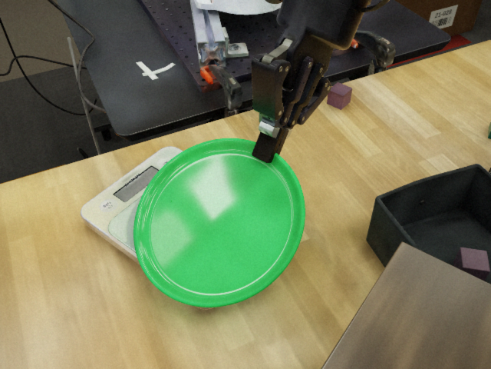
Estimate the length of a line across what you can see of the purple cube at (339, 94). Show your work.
Physical size: about 3.5 cm
Opposite edges: (335, 107), (344, 84)
Apparent size = sqrt((344 - 335)^2 + (107 - 84)^2) = 25 px
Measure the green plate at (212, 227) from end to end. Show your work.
Physical size: about 17.5 cm
Opposite edges: (155, 287), (283, 159)
Apparent size = sqrt((283 - 155)^2 + (287 - 159)^2) = 181 px
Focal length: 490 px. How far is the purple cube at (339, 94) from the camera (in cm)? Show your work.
Distance from the camera = focal length * physical size / apparent size = 490 * 3.5 / 25 = 68.6 cm
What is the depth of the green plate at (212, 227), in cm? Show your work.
Distance from the camera = focal length * physical size / apparent size = 490 * 17.5 / 181 = 47.4 cm
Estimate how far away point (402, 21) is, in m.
0.894
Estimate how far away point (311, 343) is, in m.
0.453
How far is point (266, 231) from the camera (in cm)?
46.2
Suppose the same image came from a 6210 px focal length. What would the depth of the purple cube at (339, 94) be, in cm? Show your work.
Distance from the camera = focal length * physical size / apparent size = 6210 * 3.5 / 25 = 869.4 cm
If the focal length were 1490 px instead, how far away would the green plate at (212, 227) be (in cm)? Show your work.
Distance from the camera = focal length * physical size / apparent size = 1490 * 17.5 / 181 = 144.1 cm
